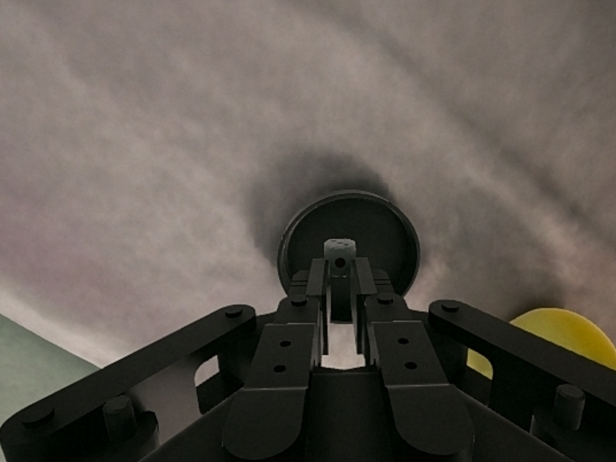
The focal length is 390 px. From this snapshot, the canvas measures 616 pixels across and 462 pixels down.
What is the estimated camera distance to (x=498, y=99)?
0.679ft

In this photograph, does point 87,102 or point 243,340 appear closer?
point 243,340

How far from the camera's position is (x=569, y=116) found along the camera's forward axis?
0.21 meters

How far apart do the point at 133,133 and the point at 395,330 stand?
17.6cm

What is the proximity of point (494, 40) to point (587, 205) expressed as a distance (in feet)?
0.39

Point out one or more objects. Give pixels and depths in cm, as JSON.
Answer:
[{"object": "white die", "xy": [338, 252], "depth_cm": 15.3}]

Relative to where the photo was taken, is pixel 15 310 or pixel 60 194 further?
pixel 15 310

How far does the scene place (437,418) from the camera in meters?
0.06

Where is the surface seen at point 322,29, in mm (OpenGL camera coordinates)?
(8, 96, -191)

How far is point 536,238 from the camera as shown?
0.785ft

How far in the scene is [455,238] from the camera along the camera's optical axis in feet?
0.77

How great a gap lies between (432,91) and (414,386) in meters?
0.17

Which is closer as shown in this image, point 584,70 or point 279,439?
point 279,439

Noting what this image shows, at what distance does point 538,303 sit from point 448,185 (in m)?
0.11

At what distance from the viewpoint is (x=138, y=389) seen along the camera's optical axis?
3.36 inches

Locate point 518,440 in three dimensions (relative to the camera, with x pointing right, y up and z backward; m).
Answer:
(0.036, -0.036, -0.064)

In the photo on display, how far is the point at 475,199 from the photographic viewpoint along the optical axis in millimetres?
228

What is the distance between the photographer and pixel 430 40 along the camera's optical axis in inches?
7.68
